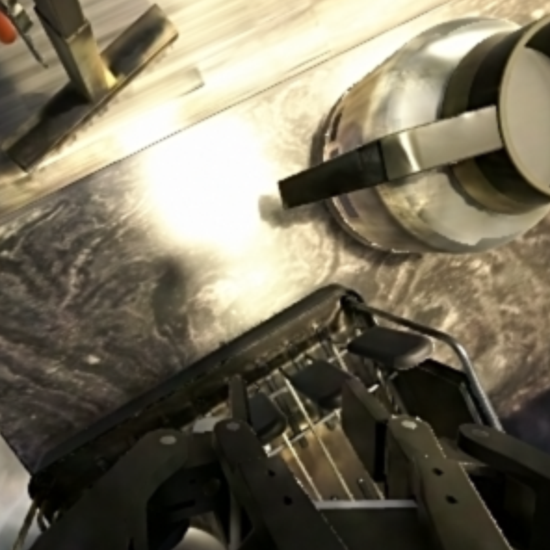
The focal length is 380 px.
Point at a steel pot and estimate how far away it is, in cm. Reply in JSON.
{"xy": [543, 93], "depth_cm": 29.2}
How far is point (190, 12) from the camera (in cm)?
113.5
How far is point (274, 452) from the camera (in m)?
0.301
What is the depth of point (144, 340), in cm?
33.6
